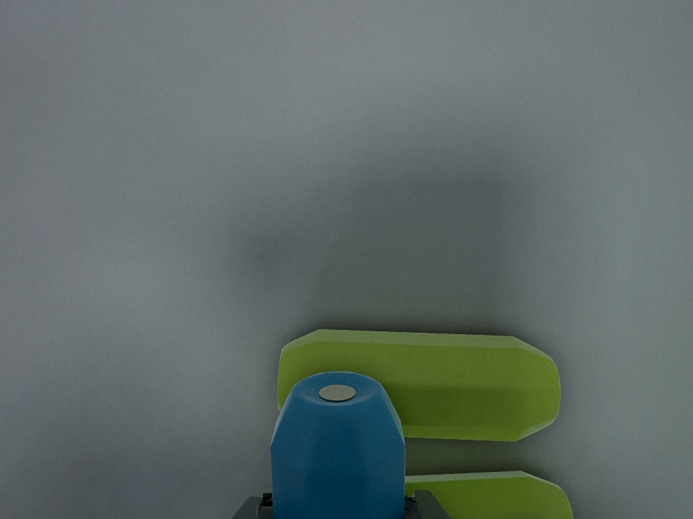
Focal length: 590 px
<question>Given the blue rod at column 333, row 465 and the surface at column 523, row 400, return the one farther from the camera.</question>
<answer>the surface at column 523, row 400</answer>
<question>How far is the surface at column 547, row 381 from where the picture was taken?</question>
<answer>0.107 m</answer>
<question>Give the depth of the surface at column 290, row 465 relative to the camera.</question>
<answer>0.077 m</answer>
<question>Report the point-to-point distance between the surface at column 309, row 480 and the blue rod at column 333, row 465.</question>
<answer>0.004 m</answer>
